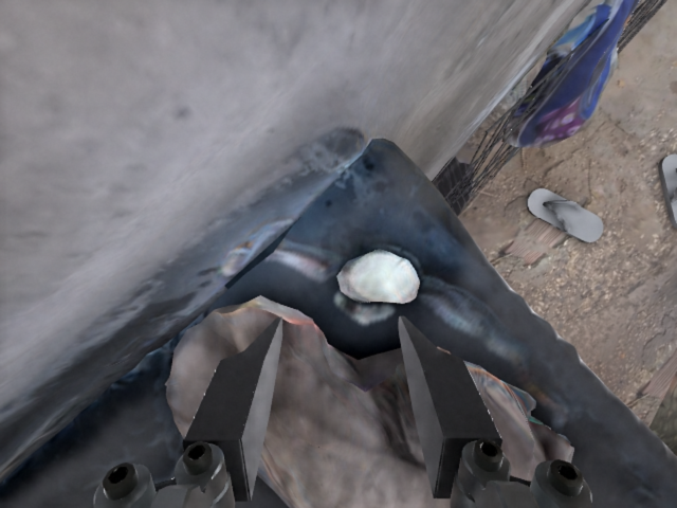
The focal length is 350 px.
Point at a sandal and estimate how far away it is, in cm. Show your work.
Location: (541, 205)
Endpoints: (529, 195), (601, 234)
Apparent size = sqrt((601 - 529)**2 + (234 - 195)**2) = 82 px
Physical size ~ 24.5 cm
Distance from the camera = focal length * physical size / apparent size = 350 * 24.5 / 82 = 104.6 cm
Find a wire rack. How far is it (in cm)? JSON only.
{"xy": [528, 92], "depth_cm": 49.5}
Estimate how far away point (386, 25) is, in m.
0.094
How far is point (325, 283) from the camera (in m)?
0.162
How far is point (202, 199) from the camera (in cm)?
12.1
